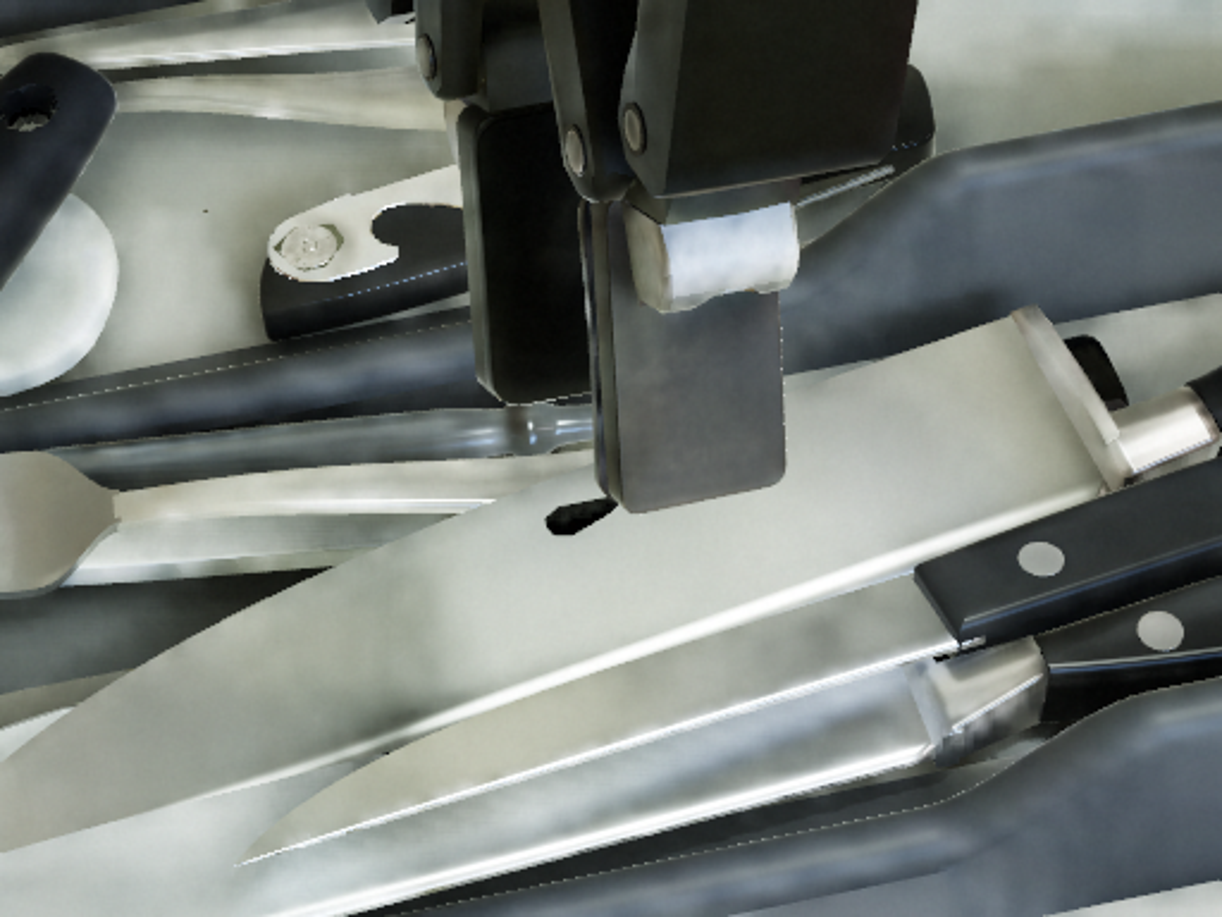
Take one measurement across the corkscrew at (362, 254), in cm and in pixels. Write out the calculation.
Real size ~ 2.3 cm
Opposite edges: (346, 193), (380, 317)
Size in pixels = sqrt((380 - 346)**2 + (317 - 193)**2) = 129 px
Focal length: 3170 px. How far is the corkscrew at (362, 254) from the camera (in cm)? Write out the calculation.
Distance = focal length * real size / size in pixels = 3170 * 2.3 / 129 = 56.5 cm
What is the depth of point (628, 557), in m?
0.50
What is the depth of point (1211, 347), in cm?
53.6
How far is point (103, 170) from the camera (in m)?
0.57
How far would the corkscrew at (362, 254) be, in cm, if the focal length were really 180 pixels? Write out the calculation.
Distance = focal length * real size / size in pixels = 180 * 2.3 / 129 = 3.2 cm
